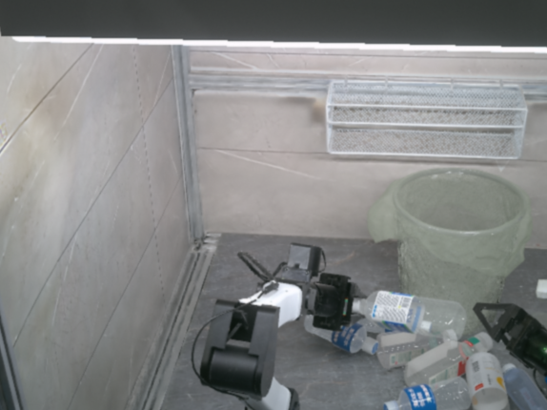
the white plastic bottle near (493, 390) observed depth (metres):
1.54
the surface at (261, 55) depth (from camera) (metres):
1.93
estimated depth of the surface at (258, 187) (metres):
2.12
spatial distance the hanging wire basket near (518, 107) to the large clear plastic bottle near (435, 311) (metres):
0.62
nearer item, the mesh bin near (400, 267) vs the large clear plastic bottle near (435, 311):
large clear plastic bottle
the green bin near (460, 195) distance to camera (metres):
1.84
